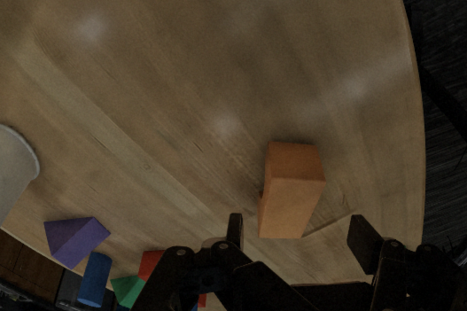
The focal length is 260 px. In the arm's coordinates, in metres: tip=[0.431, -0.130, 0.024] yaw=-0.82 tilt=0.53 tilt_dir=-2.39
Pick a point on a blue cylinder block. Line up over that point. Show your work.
Blue cylinder block: pixel (91, 288)
Spot straight below the gripper: (293, 199)
Gap right in the picture ≈ -0.250 m
Gap up in the picture ≈ -0.187 m
Picture right, in the arm's axes = (cos(yaw), sin(yaw)) = (cos(-0.82), sin(-0.82)) = (0.682, -0.731)
Picture up, in the arm's axes = (-sin(yaw), cos(yaw)) = (0.731, 0.682)
Move = gap right × picture right + gap up × picture up = -0.250 × (0.682, -0.731) + (-0.187) × (0.731, 0.682) = (-0.307, 0.055) m
Goal = tip + move = (0.431, -0.130) + (-0.307, 0.055) = (0.124, -0.075) m
Distance to move = √((-0.307)² + 0.055²) = 0.312 m
Lined up before the move (within 0.02 m)? 0.312 ≥ 0.02, so no
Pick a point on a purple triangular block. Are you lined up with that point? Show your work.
Purple triangular block: pixel (64, 244)
Spot straight below the gripper: (293, 199)
Gap right in the picture ≈ -0.244 m
Gap up in the picture ≈ -0.095 m
Picture right, in the arm's axes = (cos(yaw), sin(yaw)) = (cos(-0.82), sin(-0.82)) = (0.682, -0.731)
Picture up, in the arm's axes = (-sin(yaw), cos(yaw)) = (0.731, 0.682)
Move = gap right × picture right + gap up × picture up = -0.244 × (0.682, -0.731) + (-0.095) × (0.731, 0.682) = (-0.236, 0.114) m
Goal = tip + move = (0.431, -0.130) + (-0.236, 0.114) = (0.195, -0.016) m
Distance to move = √((-0.236)² + 0.114²) = 0.262 m
Lined up (within 0.02 m)? 0.262 ≥ 0.02, so no
